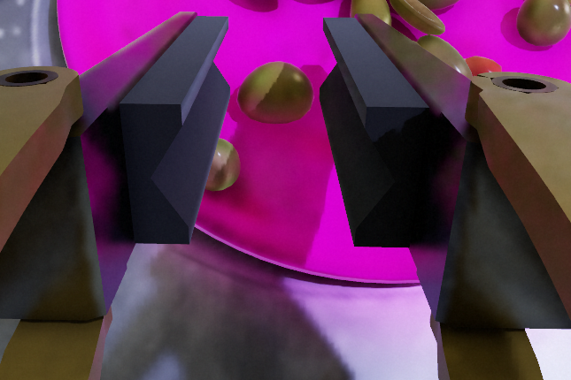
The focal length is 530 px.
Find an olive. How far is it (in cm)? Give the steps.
Location: (283, 82)
Endpoints: (237, 92), (314, 92)
Span in pixels = 314 - 237 = 77 px
Physical span: about 1.9 cm
Distance from the camera = focal length * physical span / span in pixels = 530 * 1.9 / 77 = 13.1 cm
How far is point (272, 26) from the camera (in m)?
0.147
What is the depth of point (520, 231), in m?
0.053
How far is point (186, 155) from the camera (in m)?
0.082
